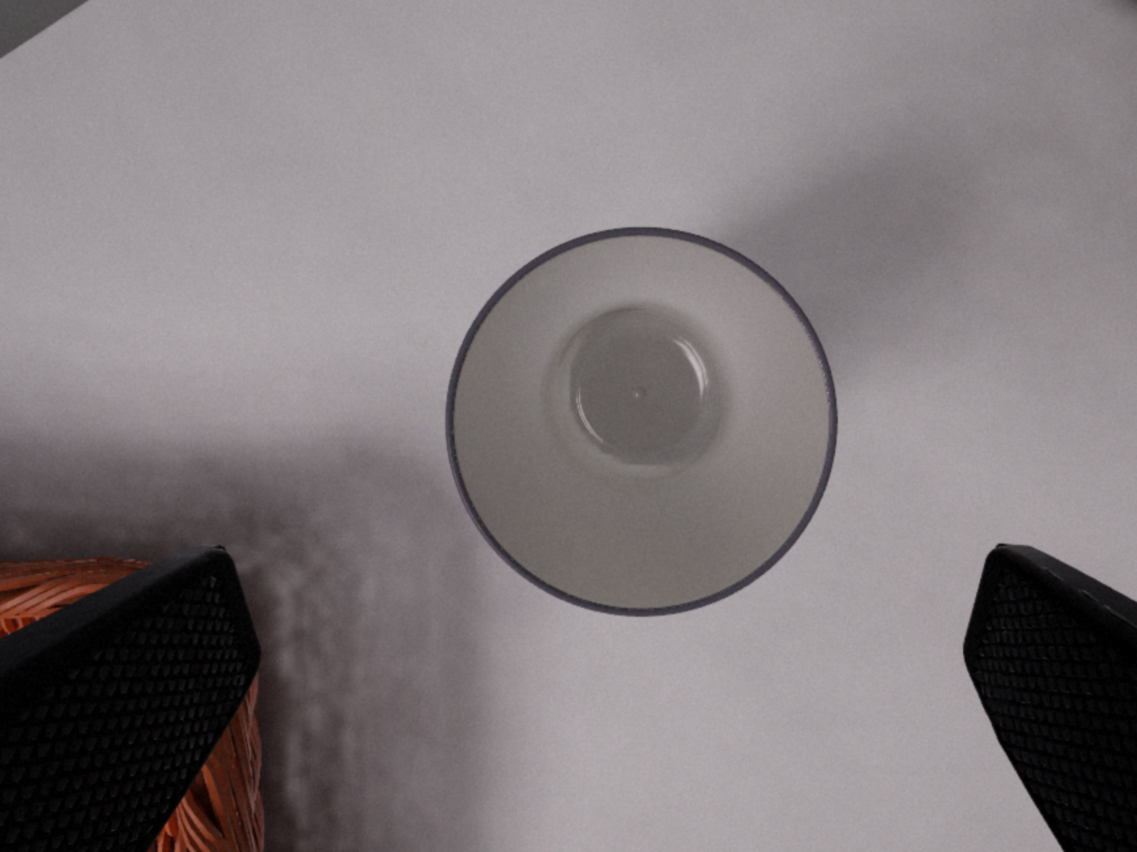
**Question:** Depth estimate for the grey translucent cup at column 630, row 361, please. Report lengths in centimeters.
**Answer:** about 19.7 cm

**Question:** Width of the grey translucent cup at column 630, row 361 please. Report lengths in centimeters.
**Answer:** about 6.9 cm

